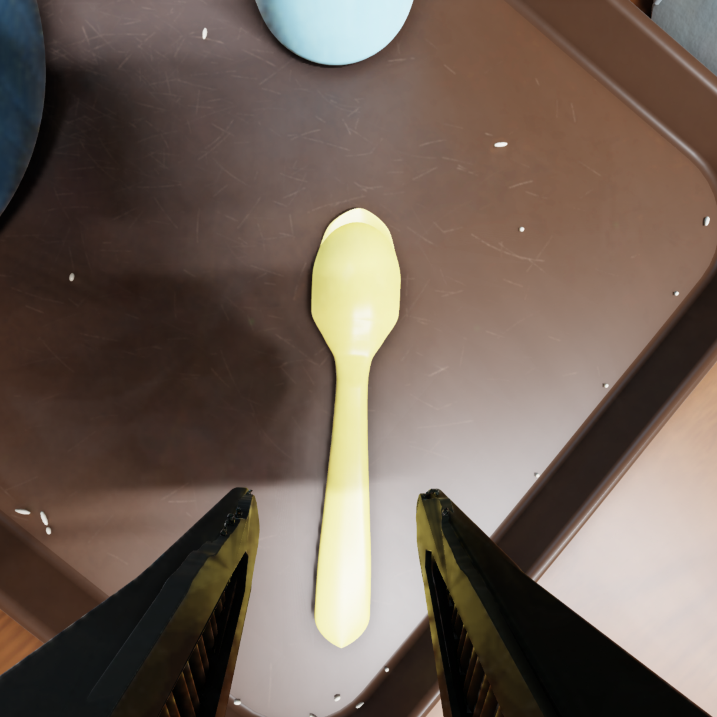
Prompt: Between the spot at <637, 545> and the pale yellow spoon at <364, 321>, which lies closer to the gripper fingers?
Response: the pale yellow spoon

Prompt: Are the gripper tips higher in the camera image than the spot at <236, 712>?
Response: yes

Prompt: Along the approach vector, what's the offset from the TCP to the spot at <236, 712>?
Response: 1.2 centimeters

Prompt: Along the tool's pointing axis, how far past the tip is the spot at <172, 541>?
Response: 4.4 centimeters

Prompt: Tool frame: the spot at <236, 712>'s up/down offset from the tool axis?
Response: down: 11.6 centimeters

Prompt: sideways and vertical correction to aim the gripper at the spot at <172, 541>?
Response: left: 6.5 centimeters, down: 6.1 centimeters

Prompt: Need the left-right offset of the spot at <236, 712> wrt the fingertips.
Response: left: 4.1 centimeters

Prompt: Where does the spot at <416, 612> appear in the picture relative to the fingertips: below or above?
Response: below

